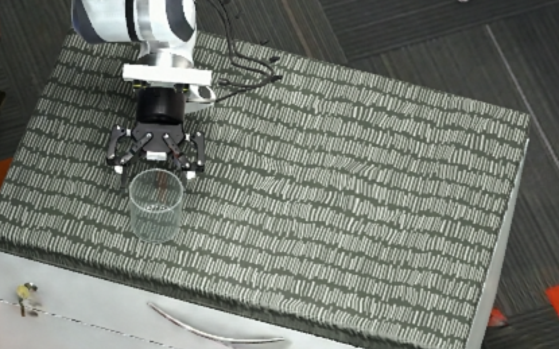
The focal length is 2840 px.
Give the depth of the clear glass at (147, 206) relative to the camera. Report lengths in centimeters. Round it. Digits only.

436

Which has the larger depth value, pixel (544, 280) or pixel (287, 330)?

pixel (544, 280)

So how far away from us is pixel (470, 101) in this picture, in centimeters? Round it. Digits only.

451

